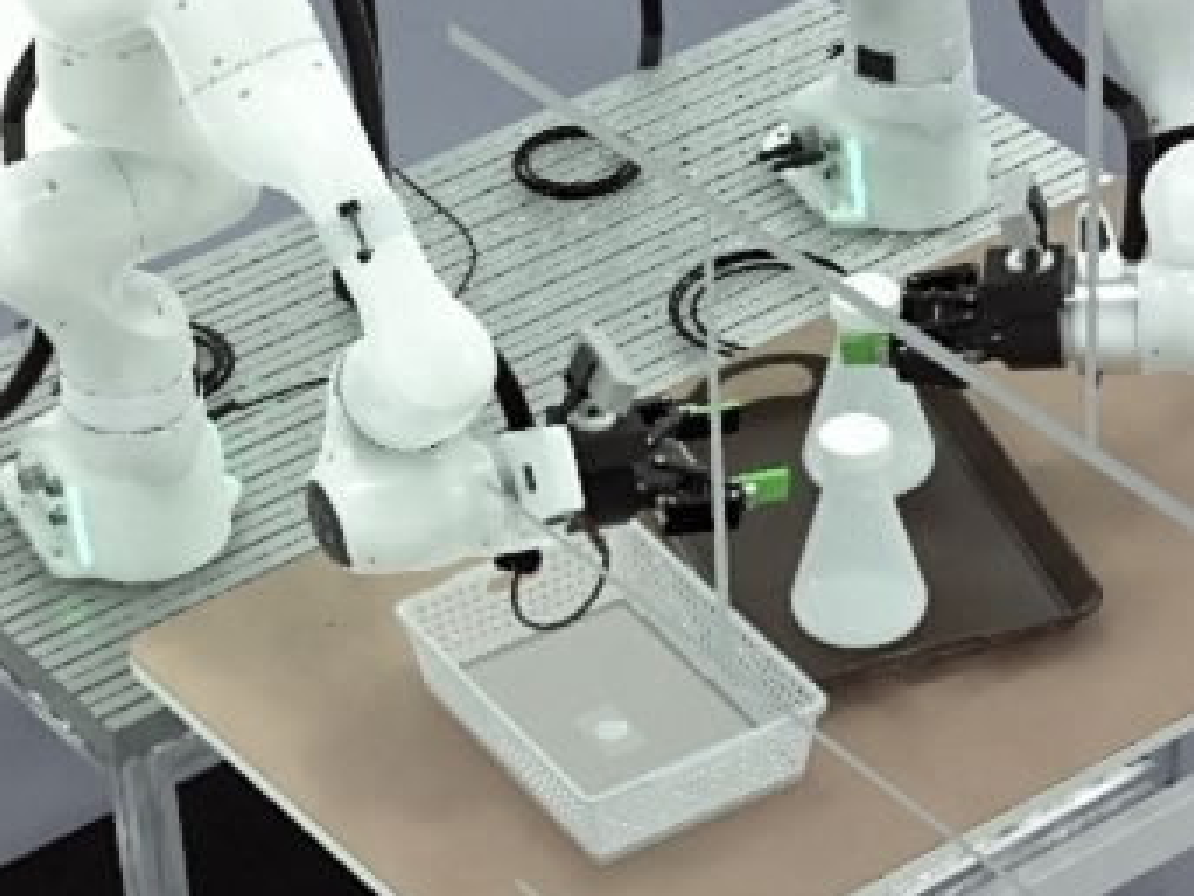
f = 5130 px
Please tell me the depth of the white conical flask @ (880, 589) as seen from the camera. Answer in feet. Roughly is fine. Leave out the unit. 13
